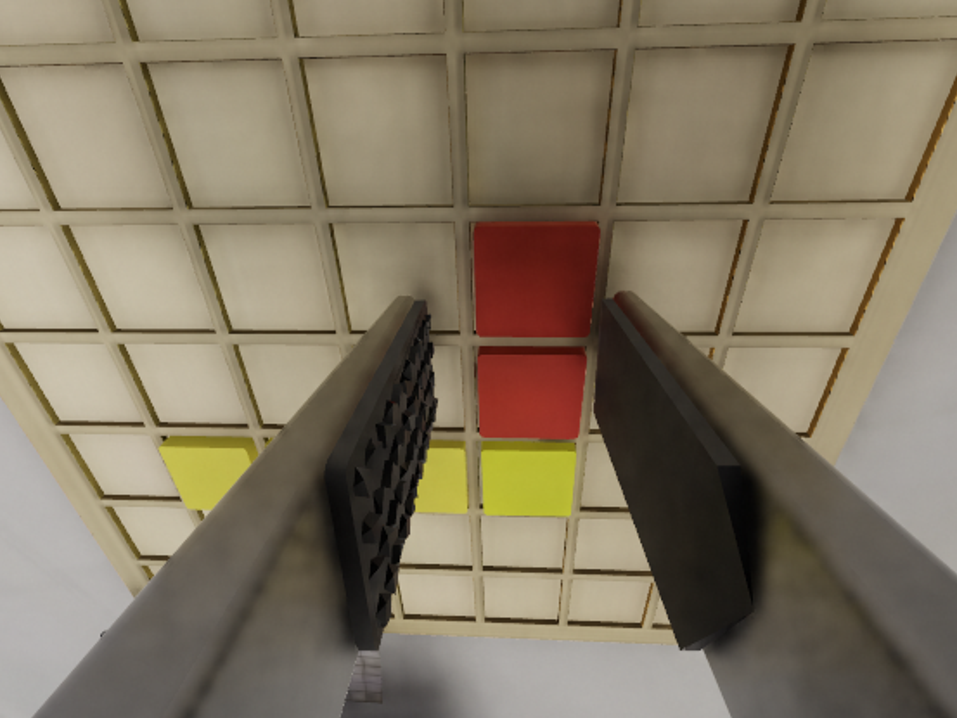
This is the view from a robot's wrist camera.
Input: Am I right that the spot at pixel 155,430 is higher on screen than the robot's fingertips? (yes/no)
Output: No.
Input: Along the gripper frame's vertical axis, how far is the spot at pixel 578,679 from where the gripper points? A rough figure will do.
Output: Down: 17 cm.
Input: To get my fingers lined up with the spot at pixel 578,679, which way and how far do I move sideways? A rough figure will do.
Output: Right: 3 cm.
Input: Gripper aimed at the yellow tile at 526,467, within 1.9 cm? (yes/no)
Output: No.
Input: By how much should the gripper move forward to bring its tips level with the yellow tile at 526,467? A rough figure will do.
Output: 2 cm.
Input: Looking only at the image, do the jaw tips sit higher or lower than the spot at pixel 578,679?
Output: Higher.
